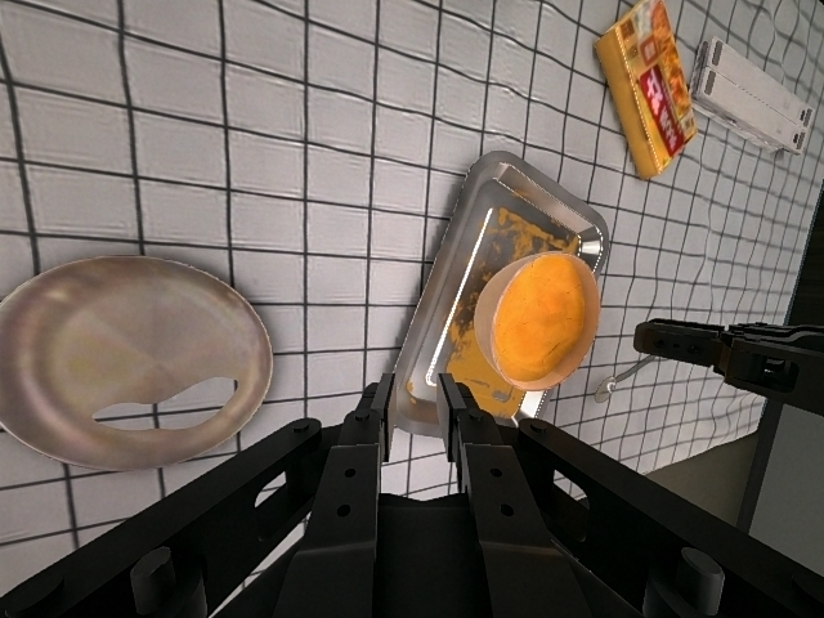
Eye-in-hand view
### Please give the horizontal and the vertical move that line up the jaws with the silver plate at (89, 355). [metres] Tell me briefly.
Jog 0.203 metres to the left and 0.009 metres up.

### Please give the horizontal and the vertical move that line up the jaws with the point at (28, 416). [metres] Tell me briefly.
Jog 0.227 metres to the left and 0.023 metres down.

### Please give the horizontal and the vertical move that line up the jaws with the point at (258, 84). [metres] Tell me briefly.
Jog 0.102 metres to the left and 0.181 metres up.

